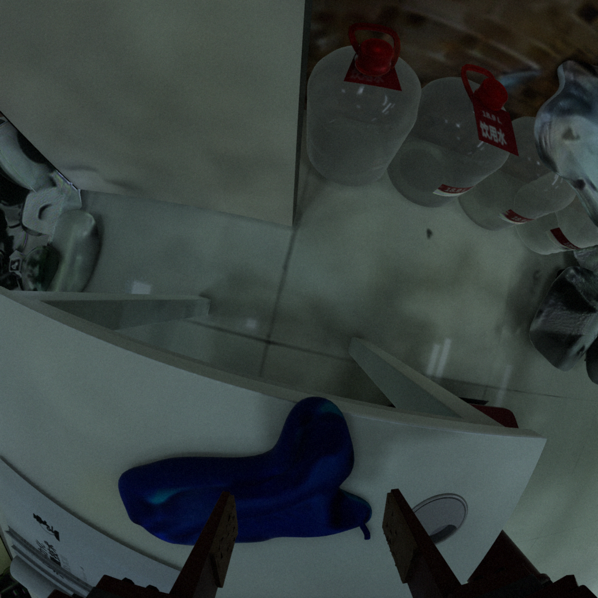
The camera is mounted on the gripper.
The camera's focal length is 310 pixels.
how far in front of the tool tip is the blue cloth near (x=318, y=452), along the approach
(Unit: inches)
2.7 inches
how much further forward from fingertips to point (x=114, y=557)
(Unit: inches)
3.0 inches
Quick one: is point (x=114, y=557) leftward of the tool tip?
yes
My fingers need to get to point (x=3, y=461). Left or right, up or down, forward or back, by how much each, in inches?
left: 13.7 inches, down: 3.6 inches, forward: 3.4 inches
